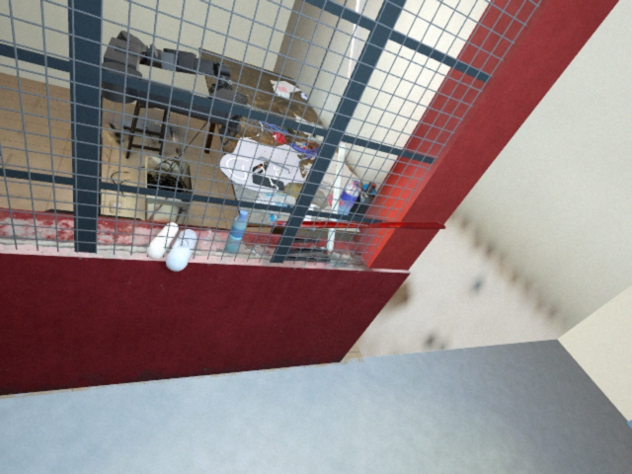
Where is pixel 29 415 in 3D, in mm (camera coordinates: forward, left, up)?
(1539, 1263, -785)

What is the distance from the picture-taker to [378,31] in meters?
0.98

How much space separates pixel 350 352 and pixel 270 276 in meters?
1.23

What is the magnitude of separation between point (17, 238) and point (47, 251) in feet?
0.29

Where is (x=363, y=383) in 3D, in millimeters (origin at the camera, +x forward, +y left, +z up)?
(2333, -320, -979)

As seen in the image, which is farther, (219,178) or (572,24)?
(219,178)

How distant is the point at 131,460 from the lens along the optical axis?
155.9cm

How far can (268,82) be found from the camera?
3141 mm

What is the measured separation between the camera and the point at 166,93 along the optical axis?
92.5 cm

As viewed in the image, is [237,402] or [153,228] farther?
[237,402]

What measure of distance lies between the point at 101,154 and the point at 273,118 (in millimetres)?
1125

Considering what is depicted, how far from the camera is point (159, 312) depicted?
1485 millimetres

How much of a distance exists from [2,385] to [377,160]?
2183 mm

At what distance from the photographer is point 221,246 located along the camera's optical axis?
1.47 metres

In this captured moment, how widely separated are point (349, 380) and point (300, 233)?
4.281ft

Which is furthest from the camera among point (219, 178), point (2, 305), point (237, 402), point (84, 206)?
point (219, 178)

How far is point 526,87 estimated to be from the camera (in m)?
1.26

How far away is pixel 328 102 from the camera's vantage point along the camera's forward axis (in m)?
2.84

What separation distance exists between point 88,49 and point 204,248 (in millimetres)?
781

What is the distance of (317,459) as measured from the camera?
1863 millimetres

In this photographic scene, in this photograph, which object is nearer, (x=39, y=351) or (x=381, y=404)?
(x=39, y=351)

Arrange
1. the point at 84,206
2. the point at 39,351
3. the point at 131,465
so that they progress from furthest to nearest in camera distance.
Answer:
the point at 131,465
the point at 39,351
the point at 84,206

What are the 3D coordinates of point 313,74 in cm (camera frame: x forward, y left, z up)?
(313.7, 2.2, 145.8)
